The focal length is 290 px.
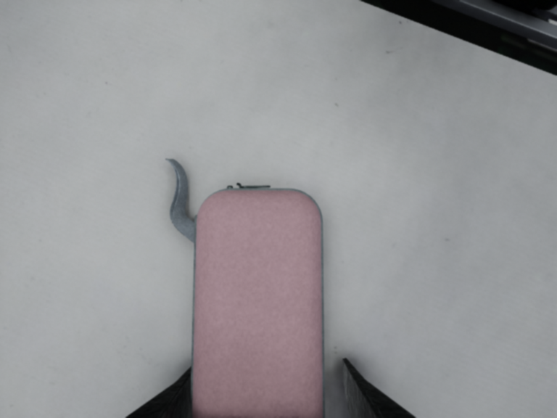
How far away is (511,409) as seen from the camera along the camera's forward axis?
195 mm

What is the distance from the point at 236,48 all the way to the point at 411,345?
0.24 meters

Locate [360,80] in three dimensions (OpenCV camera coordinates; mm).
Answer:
(59, -93, 212)

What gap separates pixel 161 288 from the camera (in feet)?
0.66

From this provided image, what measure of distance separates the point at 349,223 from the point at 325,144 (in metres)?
0.06

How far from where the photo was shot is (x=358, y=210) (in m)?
0.20

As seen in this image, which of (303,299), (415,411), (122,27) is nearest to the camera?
(303,299)

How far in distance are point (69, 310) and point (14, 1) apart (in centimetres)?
22.9

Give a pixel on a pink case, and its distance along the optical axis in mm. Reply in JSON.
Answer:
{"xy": [244, 365], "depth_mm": 141}

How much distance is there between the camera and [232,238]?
14.6cm

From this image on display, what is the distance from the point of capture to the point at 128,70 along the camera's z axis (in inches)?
8.36

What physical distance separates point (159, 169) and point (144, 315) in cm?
10.1

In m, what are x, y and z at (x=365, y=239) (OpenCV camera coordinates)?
(0.060, 0.021, 0.203)

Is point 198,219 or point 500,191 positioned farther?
point 500,191

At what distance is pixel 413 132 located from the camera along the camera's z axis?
8.25 inches

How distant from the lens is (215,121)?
21.0 cm

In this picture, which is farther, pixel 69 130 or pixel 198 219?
pixel 69 130

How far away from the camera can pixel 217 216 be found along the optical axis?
147mm
